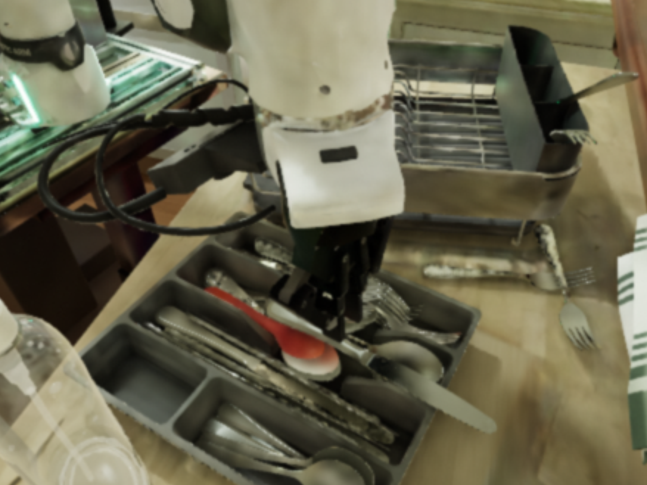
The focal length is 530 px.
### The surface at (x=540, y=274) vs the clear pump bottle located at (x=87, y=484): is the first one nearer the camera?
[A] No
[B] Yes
[A]

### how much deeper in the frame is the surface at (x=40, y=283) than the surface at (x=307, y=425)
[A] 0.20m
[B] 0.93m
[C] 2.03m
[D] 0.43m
[B]

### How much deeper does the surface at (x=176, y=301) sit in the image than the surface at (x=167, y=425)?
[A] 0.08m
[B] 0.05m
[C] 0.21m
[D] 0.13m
[D]

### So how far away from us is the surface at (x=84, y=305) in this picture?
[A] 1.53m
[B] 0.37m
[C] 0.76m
[A]

